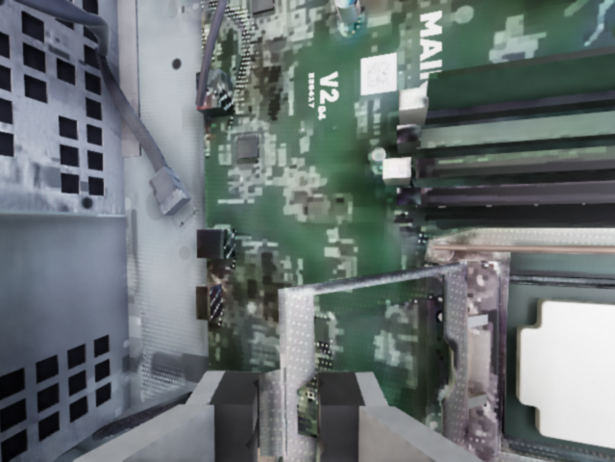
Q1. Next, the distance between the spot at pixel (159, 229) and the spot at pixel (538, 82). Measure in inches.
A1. 6.4

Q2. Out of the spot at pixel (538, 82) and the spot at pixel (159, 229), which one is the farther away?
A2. spot at pixel (159, 229)

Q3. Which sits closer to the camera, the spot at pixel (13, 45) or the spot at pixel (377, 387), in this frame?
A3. spot at pixel (377, 387)

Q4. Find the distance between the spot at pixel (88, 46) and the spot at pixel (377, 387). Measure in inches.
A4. 7.5

